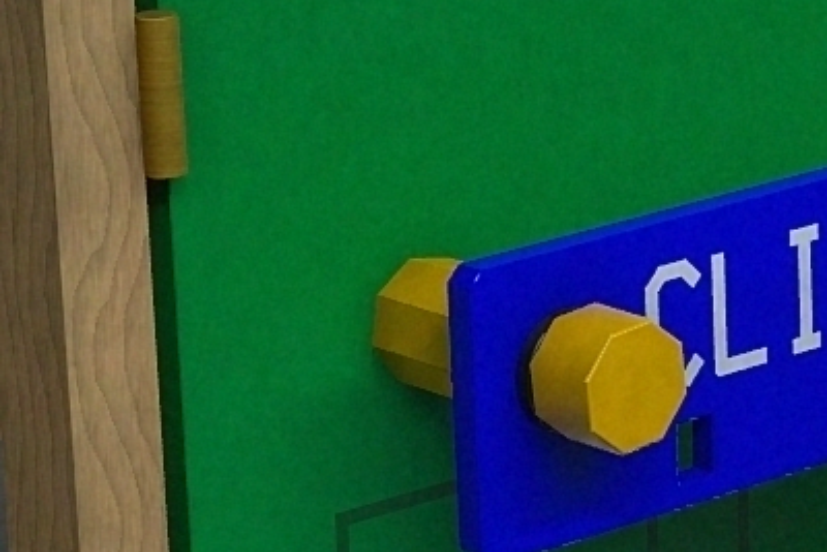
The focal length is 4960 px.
Judging by the image, how wide do you think the yellow fastener is?
I'd say 2.8 centimeters.

